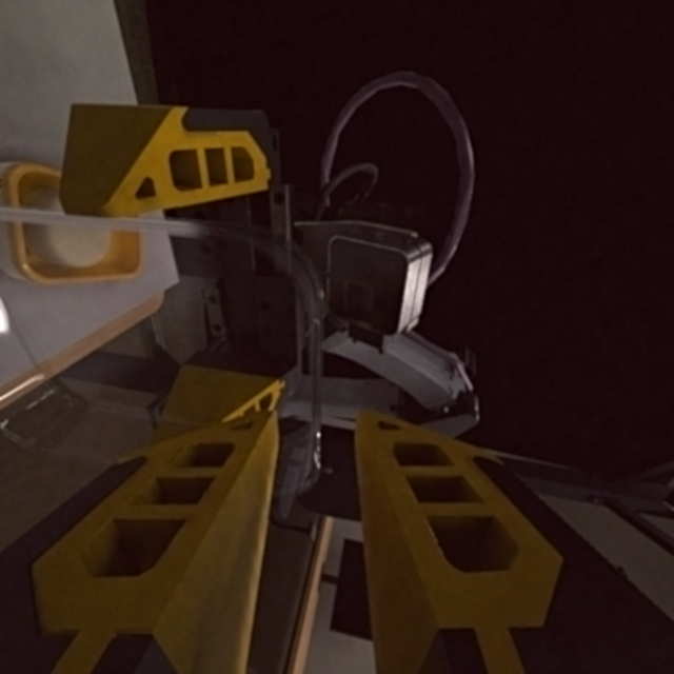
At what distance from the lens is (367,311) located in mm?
166

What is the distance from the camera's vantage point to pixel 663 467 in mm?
1082

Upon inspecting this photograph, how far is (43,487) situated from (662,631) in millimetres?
1361

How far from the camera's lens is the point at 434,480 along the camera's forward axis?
6.0 centimetres

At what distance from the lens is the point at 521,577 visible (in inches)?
1.52

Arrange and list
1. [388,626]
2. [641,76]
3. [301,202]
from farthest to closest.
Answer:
[641,76] > [301,202] > [388,626]

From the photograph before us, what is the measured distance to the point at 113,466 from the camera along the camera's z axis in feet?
0.20

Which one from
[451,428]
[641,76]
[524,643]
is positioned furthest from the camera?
[641,76]

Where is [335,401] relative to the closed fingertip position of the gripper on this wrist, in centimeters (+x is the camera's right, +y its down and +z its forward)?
(0.4, 6.7, 36.5)

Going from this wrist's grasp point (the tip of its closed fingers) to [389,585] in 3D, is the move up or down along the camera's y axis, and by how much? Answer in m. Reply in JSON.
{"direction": "down", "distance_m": 0.016}

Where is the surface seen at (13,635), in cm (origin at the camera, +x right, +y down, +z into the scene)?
(-3.2, 2.9, 3.1)

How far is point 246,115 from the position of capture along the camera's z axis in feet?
0.36

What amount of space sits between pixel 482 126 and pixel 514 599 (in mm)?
1178

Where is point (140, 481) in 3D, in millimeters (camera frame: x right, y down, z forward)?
(-34, 25, 56)

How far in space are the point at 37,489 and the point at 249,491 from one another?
1.29 metres

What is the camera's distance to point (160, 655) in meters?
0.03

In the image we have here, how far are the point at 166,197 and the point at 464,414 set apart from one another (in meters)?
0.35

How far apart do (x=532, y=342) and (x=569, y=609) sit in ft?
4.30

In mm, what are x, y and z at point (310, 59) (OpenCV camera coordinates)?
(-80, -824, 956)

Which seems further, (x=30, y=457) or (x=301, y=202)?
(x=30, y=457)

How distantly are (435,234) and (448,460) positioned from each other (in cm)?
114.0

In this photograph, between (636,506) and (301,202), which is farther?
(636,506)

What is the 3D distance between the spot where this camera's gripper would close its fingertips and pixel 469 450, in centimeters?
4.4

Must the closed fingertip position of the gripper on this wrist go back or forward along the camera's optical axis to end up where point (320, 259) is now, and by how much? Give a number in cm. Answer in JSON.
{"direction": "forward", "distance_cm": 8.4}

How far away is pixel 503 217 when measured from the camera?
1.03 metres

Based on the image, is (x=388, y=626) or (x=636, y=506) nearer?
(x=388, y=626)

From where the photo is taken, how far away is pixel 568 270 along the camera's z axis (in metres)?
1.04
